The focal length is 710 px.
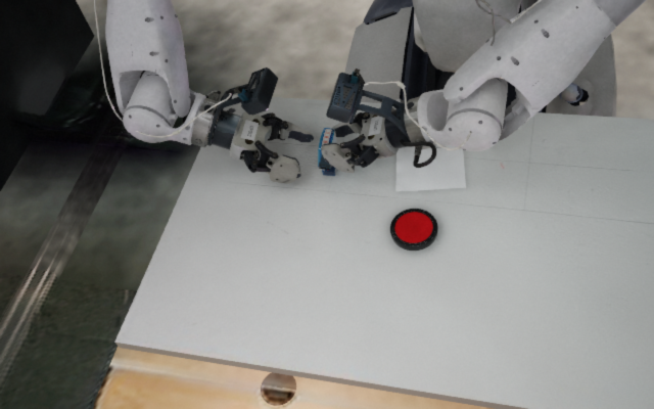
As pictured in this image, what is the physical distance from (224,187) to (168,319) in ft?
0.800

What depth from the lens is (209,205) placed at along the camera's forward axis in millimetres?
1141

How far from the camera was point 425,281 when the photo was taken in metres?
0.996

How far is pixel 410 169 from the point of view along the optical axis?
1.118 meters

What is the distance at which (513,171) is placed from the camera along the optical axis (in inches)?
42.78

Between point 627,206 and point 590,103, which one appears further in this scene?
point 590,103

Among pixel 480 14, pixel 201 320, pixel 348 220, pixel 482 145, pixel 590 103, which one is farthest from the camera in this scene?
pixel 590 103

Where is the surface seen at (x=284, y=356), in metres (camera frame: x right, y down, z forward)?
(-0.058, 0.206, 0.961)

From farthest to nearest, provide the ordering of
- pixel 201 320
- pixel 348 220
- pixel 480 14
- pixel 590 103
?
pixel 590 103 → pixel 480 14 → pixel 348 220 → pixel 201 320

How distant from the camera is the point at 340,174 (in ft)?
3.728

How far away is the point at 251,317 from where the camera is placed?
1.005 m

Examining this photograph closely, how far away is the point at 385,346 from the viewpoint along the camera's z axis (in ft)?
3.107

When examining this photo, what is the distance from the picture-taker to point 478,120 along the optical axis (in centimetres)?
91.5

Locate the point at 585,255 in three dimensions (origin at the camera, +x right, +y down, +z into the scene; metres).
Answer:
(0.359, 0.070, 0.982)

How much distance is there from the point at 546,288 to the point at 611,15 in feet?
1.187

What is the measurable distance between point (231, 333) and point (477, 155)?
469 mm

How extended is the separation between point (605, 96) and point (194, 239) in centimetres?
91.8

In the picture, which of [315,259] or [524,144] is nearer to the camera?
[315,259]

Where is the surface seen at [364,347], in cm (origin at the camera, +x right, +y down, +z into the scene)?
(5.0, 19.2, 95.1)

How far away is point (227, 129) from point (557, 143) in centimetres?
51.5

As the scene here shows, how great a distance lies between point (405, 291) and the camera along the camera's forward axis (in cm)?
99.1

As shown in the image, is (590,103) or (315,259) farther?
(590,103)

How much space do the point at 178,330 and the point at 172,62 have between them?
1.296 feet
